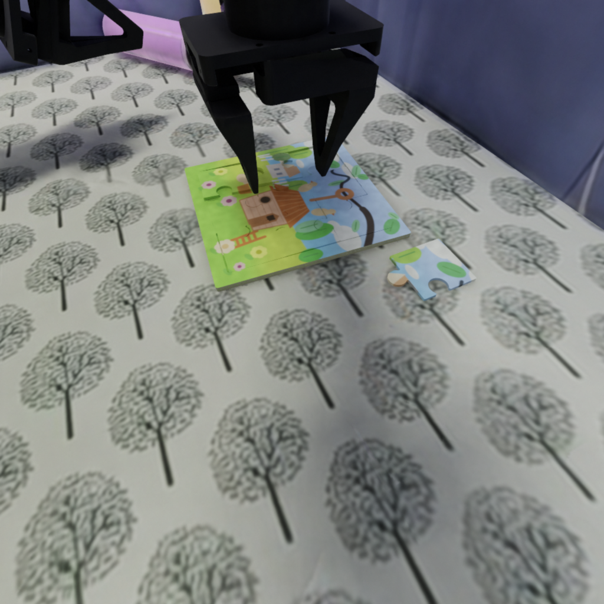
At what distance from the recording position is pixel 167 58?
42.9cm

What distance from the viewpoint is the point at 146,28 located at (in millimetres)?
421

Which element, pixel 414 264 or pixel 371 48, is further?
pixel 414 264

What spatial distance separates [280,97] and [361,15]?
0.069m

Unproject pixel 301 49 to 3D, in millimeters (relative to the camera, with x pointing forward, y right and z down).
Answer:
(177, 0, -130)

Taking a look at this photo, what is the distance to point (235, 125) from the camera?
193mm

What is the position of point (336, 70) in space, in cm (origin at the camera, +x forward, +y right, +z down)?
(19.4, 1.9, -13.1)

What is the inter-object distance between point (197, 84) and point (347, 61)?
0.300ft

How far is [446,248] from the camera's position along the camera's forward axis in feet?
0.809

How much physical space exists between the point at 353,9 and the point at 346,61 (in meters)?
0.040

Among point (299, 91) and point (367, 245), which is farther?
point (367, 245)

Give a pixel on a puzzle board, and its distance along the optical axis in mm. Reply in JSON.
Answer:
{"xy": [216, 265], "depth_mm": 240}

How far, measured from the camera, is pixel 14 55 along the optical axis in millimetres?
238

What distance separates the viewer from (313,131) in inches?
10.43

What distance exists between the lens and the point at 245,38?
0.585 ft

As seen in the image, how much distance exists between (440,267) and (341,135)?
0.370 feet

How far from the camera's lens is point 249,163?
22.8 cm
